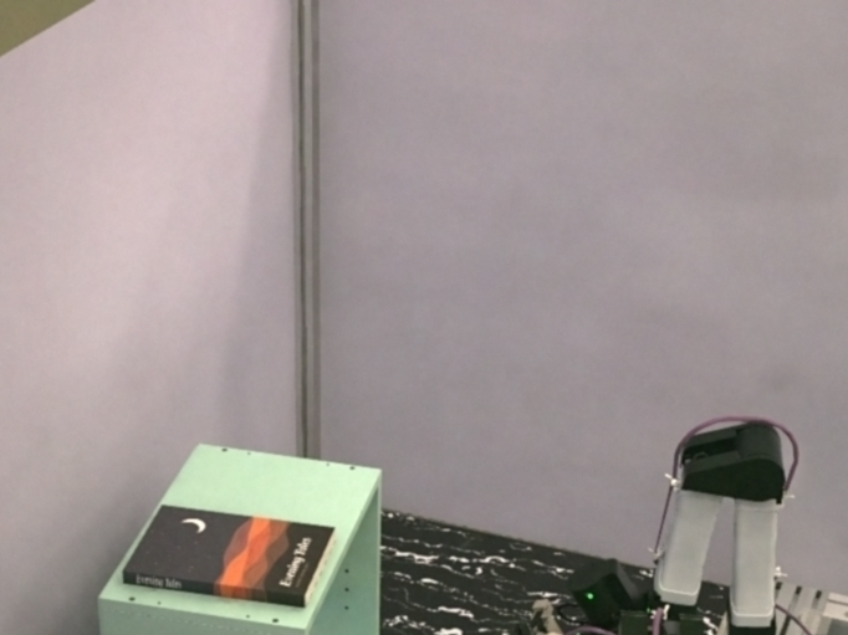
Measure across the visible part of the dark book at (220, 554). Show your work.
Real span ≈ 21.7 cm
Edge pixels: (138, 543), (323, 568)
Apparent span = √((323 − 138)² + (568 − 543)²) = 187 px
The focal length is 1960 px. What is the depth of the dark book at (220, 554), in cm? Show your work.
Distance from the camera = focal length × real span ÷ apparent span = 1960 × 21.7 ÷ 187 = 227.4 cm
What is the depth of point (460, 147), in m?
2.72
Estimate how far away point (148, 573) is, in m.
2.19
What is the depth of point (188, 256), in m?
2.52
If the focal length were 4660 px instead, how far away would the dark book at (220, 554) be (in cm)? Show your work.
Distance from the camera = focal length × real span ÷ apparent span = 4660 × 21.7 ÷ 187 = 540.8 cm
